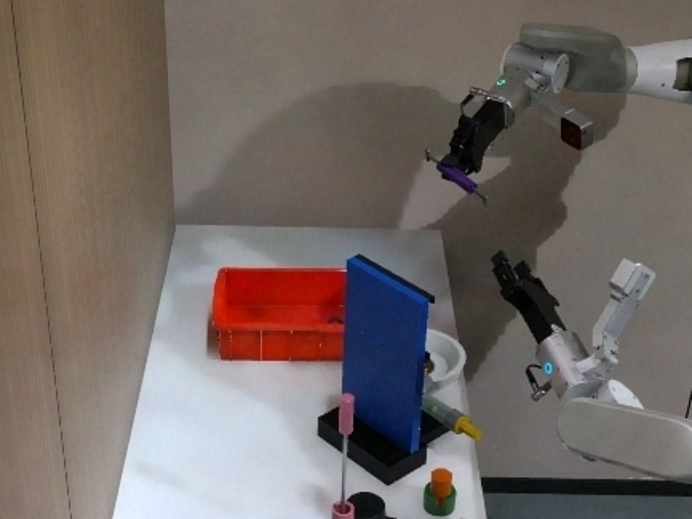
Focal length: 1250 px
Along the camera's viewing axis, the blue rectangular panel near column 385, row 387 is 1.73 m out.
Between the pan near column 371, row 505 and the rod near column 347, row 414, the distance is 0.22 m.
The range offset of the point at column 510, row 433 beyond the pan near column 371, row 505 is 0.96 m.
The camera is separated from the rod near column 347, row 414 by 1.49 m.
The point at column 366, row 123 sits 2.26 m from the camera.
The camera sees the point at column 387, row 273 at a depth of 1.68 m.
